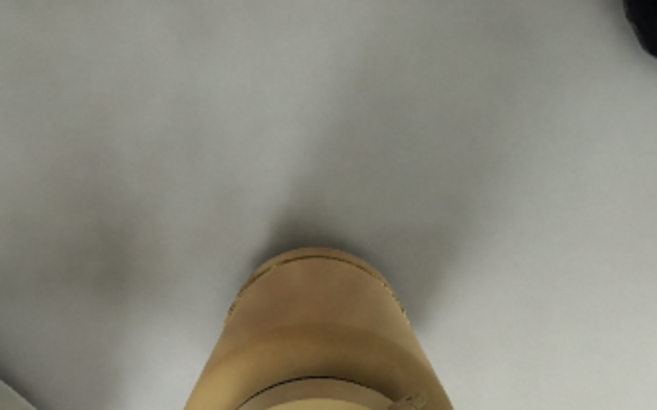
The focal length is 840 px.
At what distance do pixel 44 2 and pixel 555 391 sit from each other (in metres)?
0.336

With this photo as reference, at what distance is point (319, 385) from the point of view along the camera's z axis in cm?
22.5

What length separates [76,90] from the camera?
0.438 metres

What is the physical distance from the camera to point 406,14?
43.9 centimetres

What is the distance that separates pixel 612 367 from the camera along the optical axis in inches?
17.86

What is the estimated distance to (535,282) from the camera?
1.475 feet

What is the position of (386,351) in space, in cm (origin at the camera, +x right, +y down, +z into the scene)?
(1.7, 4.4, 24.7)

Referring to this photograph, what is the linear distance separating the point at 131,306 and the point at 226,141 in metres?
0.102

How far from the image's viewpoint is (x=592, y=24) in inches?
17.35

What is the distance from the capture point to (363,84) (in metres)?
0.440

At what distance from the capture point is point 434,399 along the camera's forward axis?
0.807 feet

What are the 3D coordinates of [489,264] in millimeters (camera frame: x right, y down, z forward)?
(85, 32, 448)

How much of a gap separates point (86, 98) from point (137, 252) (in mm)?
84

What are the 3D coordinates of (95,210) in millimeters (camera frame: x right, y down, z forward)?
(-123, 4, 442)

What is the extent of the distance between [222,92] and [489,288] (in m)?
0.174

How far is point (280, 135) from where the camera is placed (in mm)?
441
